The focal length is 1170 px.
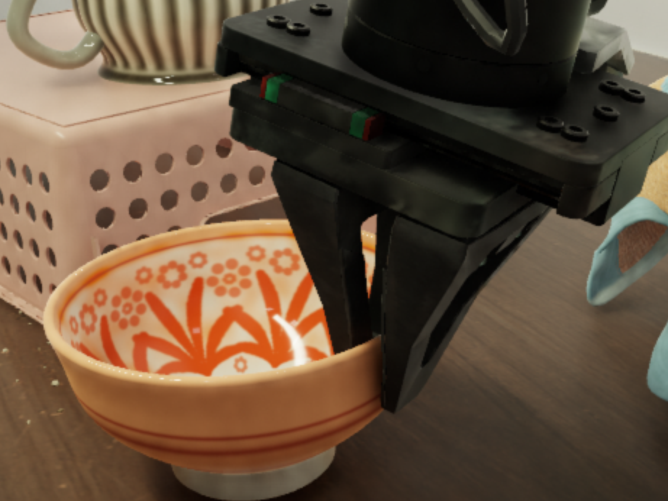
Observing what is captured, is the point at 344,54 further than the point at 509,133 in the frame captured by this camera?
Yes

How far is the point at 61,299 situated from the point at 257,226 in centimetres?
7.7

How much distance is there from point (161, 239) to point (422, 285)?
0.463 ft

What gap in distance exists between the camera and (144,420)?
314mm

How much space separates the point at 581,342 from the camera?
0.45 m

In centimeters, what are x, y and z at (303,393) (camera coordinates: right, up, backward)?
(-0.8, -3.7, -30.7)

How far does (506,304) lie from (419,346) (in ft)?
0.60

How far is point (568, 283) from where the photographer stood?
49.9 cm

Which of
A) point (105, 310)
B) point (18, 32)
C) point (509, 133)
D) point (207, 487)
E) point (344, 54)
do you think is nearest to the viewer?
point (509, 133)

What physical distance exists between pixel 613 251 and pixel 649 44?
0.57 m

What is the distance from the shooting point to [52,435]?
0.40m

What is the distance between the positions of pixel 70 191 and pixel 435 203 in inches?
8.97

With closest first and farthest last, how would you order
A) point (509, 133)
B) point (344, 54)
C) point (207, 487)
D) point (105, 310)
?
point (509, 133)
point (344, 54)
point (207, 487)
point (105, 310)

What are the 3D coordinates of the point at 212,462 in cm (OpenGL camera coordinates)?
(-3.3, -5.8, -32.0)

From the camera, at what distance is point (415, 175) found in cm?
26.8

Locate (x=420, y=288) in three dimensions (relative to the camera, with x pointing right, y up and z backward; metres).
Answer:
(0.021, -0.009, -0.280)

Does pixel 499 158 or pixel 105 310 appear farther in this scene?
pixel 105 310

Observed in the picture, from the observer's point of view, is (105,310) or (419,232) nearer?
(419,232)

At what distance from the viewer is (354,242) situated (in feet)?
0.97

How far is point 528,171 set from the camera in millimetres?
255

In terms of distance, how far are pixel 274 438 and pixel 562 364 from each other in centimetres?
15.3

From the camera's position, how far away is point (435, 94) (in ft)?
0.86

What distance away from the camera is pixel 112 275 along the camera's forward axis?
15.05 inches
